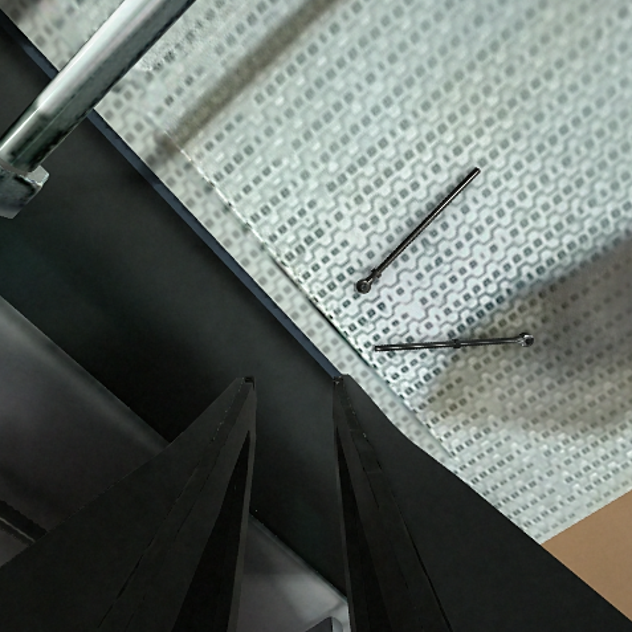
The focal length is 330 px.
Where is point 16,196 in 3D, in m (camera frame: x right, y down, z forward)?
(-0.097, -0.039, 0.096)

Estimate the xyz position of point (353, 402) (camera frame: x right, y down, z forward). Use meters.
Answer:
(0.008, 0.018, 0.077)

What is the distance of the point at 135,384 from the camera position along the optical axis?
4.18 inches

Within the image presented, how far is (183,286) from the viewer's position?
0.572 feet

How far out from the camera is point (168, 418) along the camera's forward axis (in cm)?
11.0

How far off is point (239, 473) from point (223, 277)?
17.2 centimetres

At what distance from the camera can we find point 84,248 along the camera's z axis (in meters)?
0.124

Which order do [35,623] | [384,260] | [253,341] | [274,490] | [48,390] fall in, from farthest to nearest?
[384,260], [253,341], [274,490], [48,390], [35,623]

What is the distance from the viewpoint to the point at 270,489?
13.3 cm

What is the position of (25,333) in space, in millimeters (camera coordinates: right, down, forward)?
(-81, 4, 88)

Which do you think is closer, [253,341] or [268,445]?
[268,445]

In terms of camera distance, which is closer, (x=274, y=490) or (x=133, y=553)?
(x=133, y=553)

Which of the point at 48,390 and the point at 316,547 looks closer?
the point at 48,390

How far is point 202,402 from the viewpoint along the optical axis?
0.129 m

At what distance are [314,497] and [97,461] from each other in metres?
0.091

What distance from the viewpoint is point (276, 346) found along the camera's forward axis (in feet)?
0.773

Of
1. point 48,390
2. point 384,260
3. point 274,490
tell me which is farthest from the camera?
point 384,260

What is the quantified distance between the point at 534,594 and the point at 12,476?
0.137 meters

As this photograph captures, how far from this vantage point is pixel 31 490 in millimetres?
107

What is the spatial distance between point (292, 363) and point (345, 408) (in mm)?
170

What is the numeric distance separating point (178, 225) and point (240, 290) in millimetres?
66

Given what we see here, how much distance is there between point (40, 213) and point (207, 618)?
0.443 ft

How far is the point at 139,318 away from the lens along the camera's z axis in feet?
0.417
